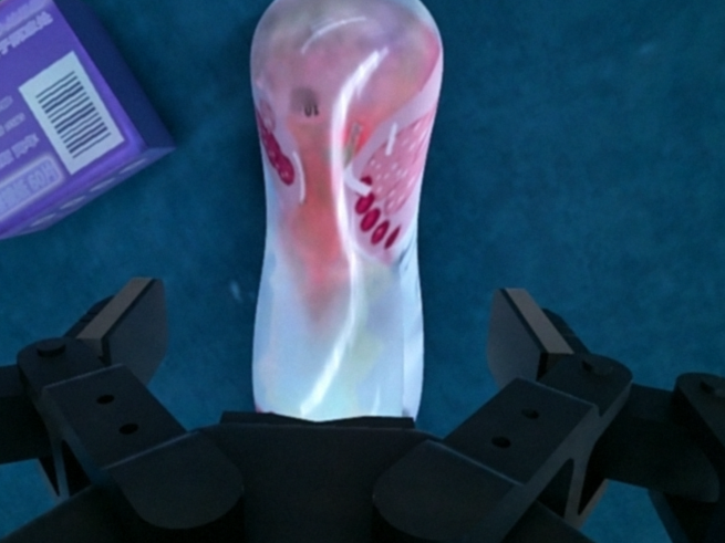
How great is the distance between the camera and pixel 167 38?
23.7 centimetres

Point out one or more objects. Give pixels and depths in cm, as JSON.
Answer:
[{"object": "purple box", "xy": [52, 133], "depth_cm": 20.1}]

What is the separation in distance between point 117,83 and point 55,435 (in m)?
0.162

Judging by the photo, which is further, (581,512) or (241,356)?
(241,356)

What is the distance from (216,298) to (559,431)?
0.664 feet

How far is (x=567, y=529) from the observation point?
7.4 cm

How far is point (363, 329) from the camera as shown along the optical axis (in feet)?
0.663

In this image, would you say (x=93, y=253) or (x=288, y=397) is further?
(x=93, y=253)

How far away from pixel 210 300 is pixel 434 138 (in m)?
0.121

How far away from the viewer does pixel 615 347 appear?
0.899ft

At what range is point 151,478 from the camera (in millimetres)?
65

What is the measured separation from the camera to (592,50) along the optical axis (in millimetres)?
246

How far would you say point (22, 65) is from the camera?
19.6cm

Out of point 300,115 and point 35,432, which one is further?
point 300,115

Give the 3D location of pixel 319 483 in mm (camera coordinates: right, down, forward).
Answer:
(-6, 28, 78)

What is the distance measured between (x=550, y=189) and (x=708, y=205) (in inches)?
2.69

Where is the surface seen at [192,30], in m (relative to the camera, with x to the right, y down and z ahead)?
(-0.070, -0.099, 0.237)

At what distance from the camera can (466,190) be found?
256 mm
